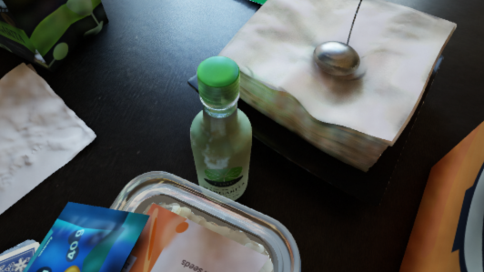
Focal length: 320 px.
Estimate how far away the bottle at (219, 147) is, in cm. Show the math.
Physical size ≈ 4.4 cm
Edge pixels: (192, 147), (250, 147)
Size in the image = 250 − 192 = 58 px
Distance = focal length × physical size ÷ size in the image = 320 × 4.4 ÷ 58 = 24.3 cm
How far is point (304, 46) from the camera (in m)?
0.307
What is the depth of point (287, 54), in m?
0.300
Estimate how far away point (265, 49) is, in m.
0.304
